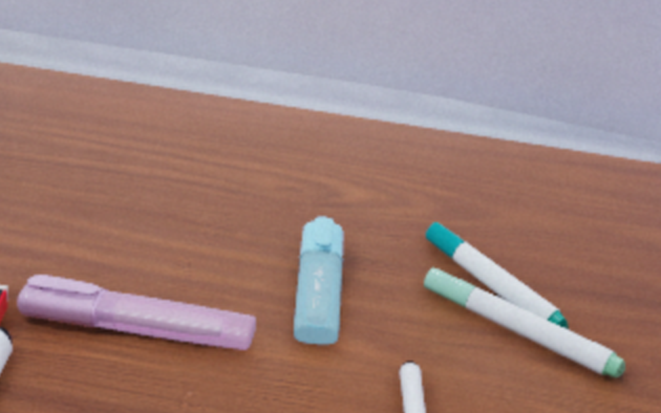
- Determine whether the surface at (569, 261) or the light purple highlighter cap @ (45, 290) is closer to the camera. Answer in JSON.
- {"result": "light purple highlighter cap @ (45, 290)"}
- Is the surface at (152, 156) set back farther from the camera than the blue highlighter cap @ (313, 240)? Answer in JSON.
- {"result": true}
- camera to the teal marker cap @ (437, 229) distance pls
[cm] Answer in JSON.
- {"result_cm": 73.7}
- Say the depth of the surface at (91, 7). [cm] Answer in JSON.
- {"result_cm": 99.4}
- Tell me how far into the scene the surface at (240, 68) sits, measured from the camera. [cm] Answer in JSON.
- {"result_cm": 98.8}
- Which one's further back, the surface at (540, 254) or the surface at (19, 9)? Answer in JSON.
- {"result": "surface at (19, 9)"}
